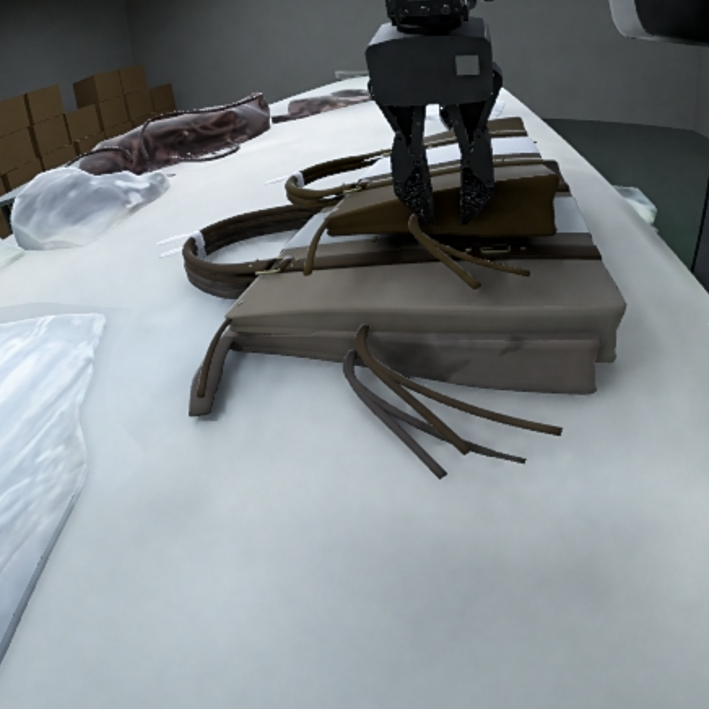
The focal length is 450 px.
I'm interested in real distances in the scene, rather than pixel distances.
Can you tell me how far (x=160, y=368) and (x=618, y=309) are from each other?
0.416m

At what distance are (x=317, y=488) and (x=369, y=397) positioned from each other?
0.082m

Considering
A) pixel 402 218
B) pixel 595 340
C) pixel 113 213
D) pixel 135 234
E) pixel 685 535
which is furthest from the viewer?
pixel 113 213

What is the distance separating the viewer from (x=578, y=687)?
0.163 metres

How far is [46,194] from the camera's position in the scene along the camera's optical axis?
2.905 feet

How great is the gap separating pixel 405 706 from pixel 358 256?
38.2 cm

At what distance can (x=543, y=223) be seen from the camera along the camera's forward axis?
34.4 cm

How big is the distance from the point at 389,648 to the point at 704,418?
0.278 meters

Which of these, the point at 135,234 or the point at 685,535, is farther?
the point at 135,234

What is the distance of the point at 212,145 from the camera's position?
4.765 feet

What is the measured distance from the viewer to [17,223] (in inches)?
34.84

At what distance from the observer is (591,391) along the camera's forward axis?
0.314 metres

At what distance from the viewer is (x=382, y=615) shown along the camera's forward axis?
8.63 inches

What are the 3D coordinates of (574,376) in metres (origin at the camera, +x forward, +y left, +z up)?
(0.310, -0.163, -0.019)

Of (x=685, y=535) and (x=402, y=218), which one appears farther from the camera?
(x=402, y=218)

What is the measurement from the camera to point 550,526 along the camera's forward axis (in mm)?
242

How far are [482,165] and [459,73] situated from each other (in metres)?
0.081

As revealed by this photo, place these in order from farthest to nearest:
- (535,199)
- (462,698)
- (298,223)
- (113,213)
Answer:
(113,213) > (298,223) > (535,199) > (462,698)

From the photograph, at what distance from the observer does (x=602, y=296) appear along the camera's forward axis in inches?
11.40

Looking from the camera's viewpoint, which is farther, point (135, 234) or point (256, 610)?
point (135, 234)

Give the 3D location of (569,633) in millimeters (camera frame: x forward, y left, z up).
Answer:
(187, -107, -149)

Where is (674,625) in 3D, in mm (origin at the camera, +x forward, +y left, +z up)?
(170, -164, -152)

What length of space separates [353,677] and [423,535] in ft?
0.313
